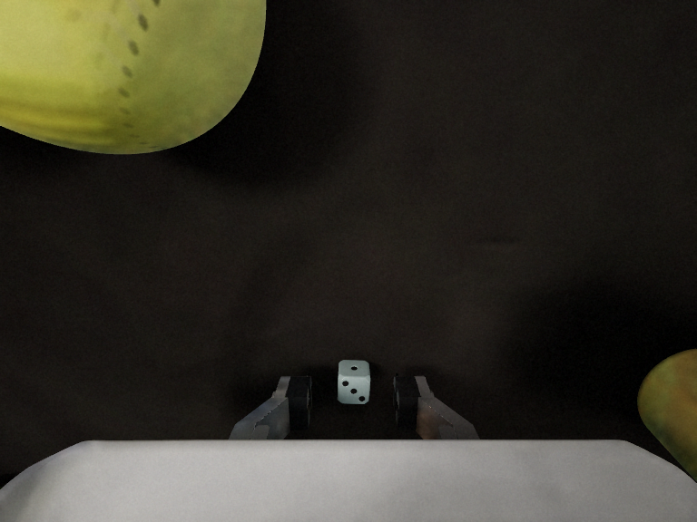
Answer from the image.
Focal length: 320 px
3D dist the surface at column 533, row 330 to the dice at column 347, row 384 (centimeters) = 9.9
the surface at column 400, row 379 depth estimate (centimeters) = 14.9
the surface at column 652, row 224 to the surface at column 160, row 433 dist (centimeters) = 27.8
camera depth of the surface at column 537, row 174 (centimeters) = 14.2
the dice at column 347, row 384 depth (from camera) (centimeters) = 15.3
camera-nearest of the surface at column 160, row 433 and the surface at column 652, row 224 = surface at column 652, row 224
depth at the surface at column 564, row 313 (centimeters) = 16.0
